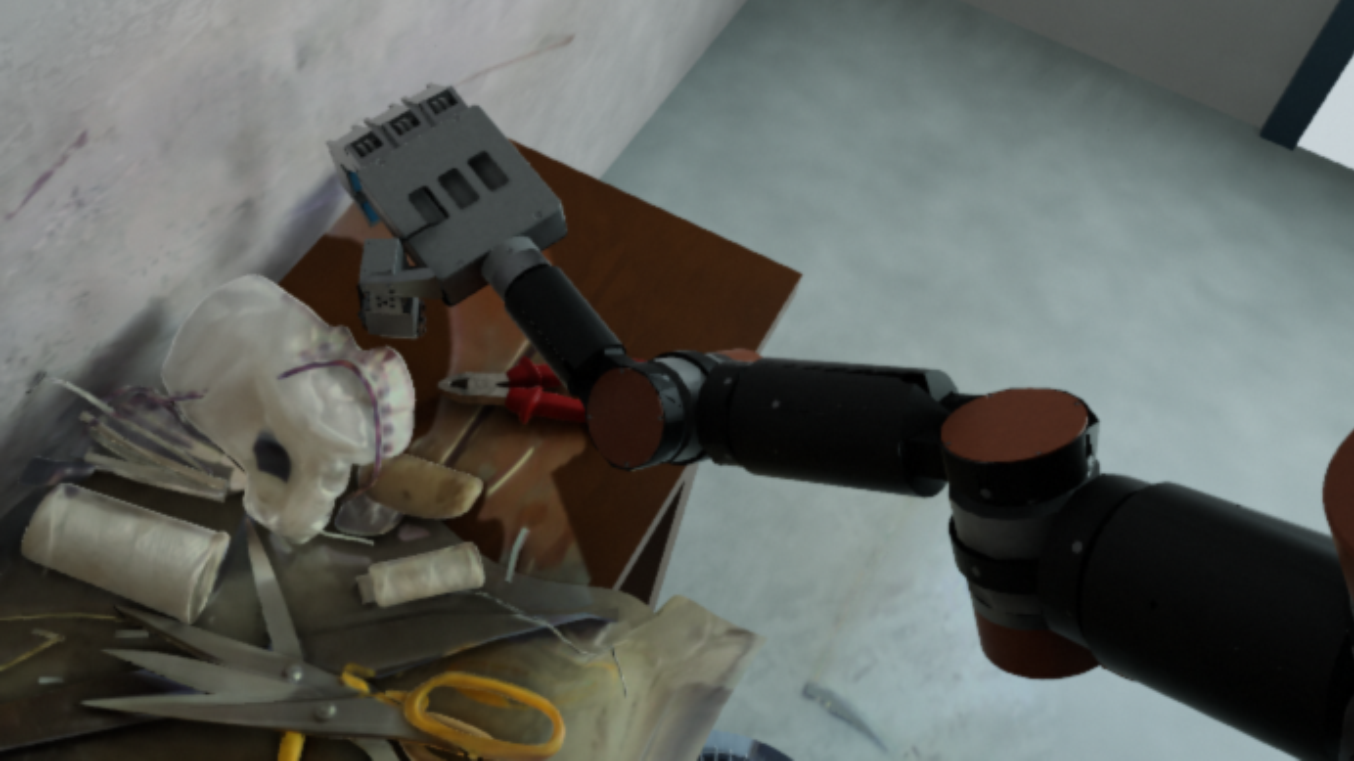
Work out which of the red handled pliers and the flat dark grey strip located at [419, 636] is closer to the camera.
the flat dark grey strip
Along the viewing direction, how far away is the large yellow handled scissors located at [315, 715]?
roughly 88.8 centimeters
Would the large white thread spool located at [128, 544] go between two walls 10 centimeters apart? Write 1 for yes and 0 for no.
1
